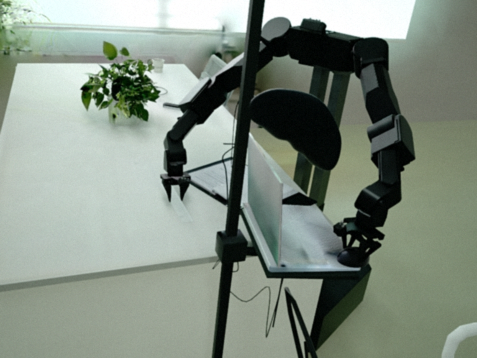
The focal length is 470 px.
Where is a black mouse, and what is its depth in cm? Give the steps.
Position in the image: (345, 254)
Opposite edges: (353, 246), (353, 267)
Size in pixels = 267 - 246 = 21 px
True size ~ 5.9 cm
Depth = focal length * true size / size in pixels = 470 * 5.9 / 21 = 132.0 cm
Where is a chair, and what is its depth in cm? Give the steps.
Position in the image: (456, 334)
Opposite edges: (441, 355), (474, 322)
Size in pixels = sqrt((474 - 441)**2 + (355 - 322)**2) = 47 px
True size ~ 14.1 cm
Depth = focal length * true size / size in pixels = 470 * 14.1 / 47 = 141.0 cm
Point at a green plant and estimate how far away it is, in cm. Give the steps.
Position in the image: (133, 92)
Opposite edges: (81, 98), (156, 89)
Size in pixels = sqrt((156 - 81)**2 + (98 - 89)**2) = 76 px
True size ~ 37.6 cm
Depth = focal length * true size / size in pixels = 470 * 37.6 / 76 = 232.5 cm
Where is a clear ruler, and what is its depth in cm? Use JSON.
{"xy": [179, 206], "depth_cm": 173.4}
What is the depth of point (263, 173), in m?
1.270
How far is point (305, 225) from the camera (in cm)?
145.7
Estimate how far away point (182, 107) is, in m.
1.782
